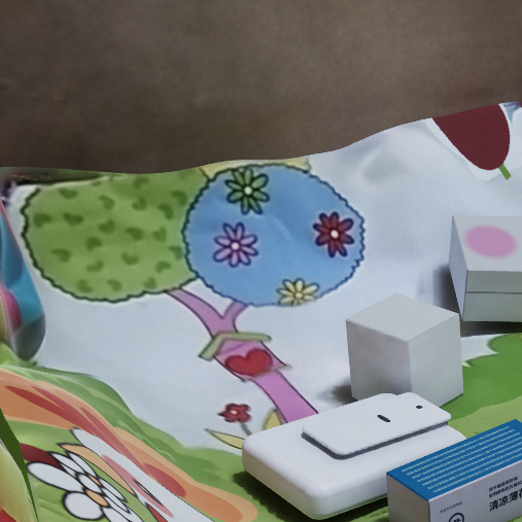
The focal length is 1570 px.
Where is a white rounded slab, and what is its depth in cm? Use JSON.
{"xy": [343, 447], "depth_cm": 65.3}
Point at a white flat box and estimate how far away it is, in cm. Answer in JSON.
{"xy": [492, 282], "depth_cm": 78.3}
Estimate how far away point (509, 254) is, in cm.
79.7
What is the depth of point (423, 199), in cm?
87.9
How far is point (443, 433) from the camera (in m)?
0.674
